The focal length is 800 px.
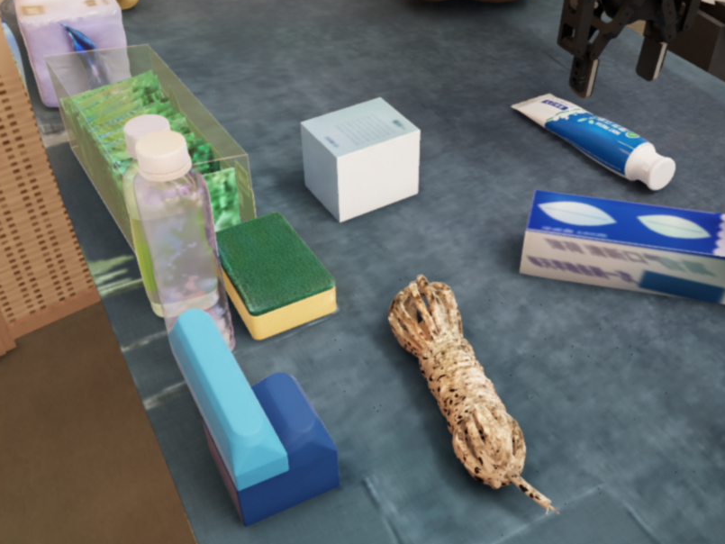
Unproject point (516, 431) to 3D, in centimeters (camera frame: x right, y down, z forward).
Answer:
(9.6, 10.0, 49.9)

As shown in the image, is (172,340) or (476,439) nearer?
(476,439)

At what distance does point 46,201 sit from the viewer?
58.68 inches

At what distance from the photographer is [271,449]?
45.3 cm

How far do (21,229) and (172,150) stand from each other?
1.130m

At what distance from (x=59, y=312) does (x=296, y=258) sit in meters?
1.143

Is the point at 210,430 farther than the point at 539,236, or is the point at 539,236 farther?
the point at 539,236

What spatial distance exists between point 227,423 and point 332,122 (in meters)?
0.345

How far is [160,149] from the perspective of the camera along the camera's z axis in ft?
1.591

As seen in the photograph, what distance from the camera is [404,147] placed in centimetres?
70.5

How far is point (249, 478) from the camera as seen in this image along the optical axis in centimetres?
45.7

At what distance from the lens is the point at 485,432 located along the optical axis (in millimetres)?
488

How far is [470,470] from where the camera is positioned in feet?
1.605

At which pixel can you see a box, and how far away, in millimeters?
(348, 168), 685 millimeters

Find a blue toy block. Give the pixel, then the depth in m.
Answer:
[259, 456], 0.451 m

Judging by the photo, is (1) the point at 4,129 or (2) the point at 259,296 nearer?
(2) the point at 259,296

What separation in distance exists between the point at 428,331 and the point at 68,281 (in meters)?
1.222

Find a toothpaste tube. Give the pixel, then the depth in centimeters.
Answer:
[608, 150], 75.6 centimeters

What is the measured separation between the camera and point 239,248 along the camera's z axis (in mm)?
644

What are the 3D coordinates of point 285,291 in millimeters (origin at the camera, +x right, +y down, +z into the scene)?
(-58, 15, 603)
